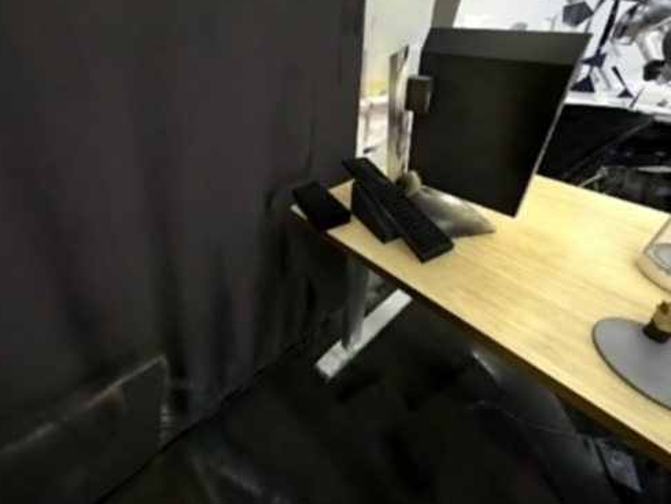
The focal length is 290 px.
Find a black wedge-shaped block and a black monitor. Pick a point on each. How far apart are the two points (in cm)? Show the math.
Black wedge-shaped block: at (368, 206), depth ≈ 64.4 cm
Black monitor: at (524, 76), depth ≈ 48.3 cm
Offset in the image plane ≈ 32.6 cm
Depth offset = 64.4 - 48.3 = 16.1 cm
Total distance = √(offset in the image plane² + depth offset²) = √(32.6² + 16.1²) = 36.4 cm
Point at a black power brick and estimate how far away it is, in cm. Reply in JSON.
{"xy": [328, 212], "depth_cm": 66.3}
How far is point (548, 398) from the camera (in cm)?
113.5
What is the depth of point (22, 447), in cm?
58.4
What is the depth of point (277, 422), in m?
1.029
